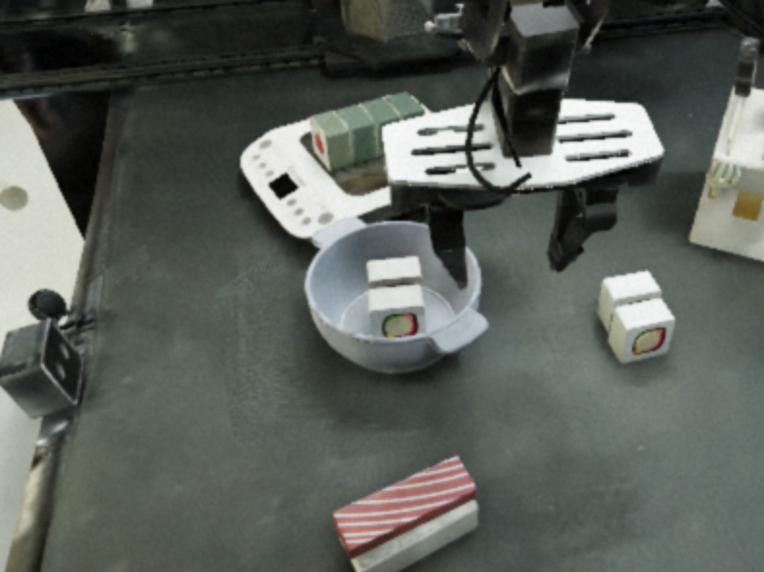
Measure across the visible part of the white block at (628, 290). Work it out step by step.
Actual span ≈ 4.8 cm
Opposite edges: (597, 311), (651, 276)
Span in pixels = √((651 - 597)² + (311 - 276)²) = 64 px
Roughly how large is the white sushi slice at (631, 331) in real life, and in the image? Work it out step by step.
Actual span ≈ 4.7 cm
Opposite edges: (608, 337), (674, 323)
Span in pixels = √((674 - 608)² + (337 - 323)²) = 67 px
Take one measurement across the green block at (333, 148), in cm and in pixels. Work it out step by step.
Actual span ≈ 4.8 cm
Opposite edges: (324, 112), (338, 168)
Span in pixels = √((338 - 324)² + (168 - 112)²) = 58 px
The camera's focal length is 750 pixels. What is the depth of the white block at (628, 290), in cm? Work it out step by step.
Distance from the camera = focal length · actual span / span in pixels = 750 · 4.8 / 64 = 56.2 cm
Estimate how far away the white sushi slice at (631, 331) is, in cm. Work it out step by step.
Distance from the camera = focal length · actual span / span in pixels = 750 · 4.7 / 67 = 52.6 cm
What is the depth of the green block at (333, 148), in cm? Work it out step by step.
Distance from the camera = focal length · actual span / span in pixels = 750 · 4.8 / 58 = 62.1 cm
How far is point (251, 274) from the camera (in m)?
0.592
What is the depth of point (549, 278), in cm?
59.9
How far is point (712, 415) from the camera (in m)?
0.502
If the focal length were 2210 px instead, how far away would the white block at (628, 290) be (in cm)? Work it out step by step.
Distance from the camera = focal length · actual span / span in pixels = 2210 · 4.8 / 64 = 165.8 cm
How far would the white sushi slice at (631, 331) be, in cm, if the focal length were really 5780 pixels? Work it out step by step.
Distance from the camera = focal length · actual span / span in pixels = 5780 · 4.7 / 67 = 405.5 cm
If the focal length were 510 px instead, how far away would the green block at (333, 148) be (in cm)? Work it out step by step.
Distance from the camera = focal length · actual span / span in pixels = 510 · 4.8 / 58 = 42.2 cm
